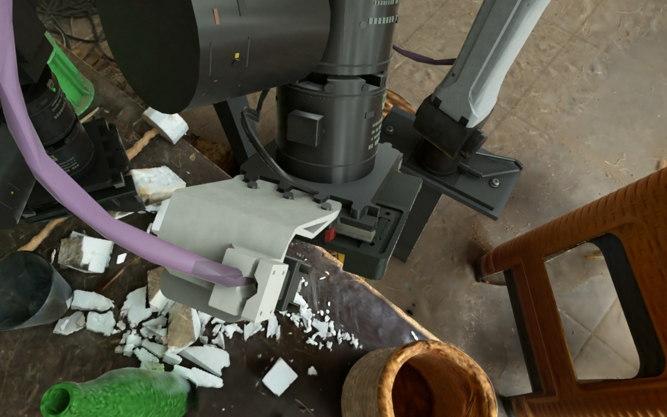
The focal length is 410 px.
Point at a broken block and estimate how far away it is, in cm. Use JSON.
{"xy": [73, 254], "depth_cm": 54.9}
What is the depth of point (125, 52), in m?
0.142
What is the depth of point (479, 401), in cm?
28.6
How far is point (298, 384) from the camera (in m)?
0.512
